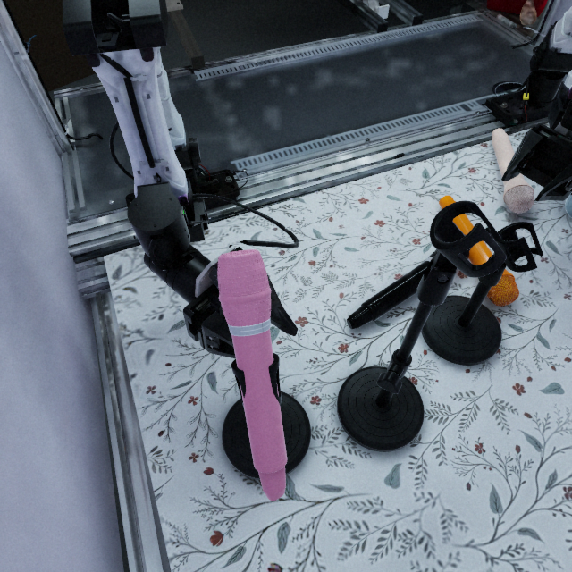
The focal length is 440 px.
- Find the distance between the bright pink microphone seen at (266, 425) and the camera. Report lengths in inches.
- 15.4 in
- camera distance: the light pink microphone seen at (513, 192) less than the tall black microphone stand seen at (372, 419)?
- no
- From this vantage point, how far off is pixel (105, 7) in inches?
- 17.7 in
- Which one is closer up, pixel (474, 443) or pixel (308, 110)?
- pixel (474, 443)
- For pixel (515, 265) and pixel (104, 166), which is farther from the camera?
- pixel (104, 166)
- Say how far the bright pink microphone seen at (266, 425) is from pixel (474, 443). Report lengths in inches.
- 12.5 in
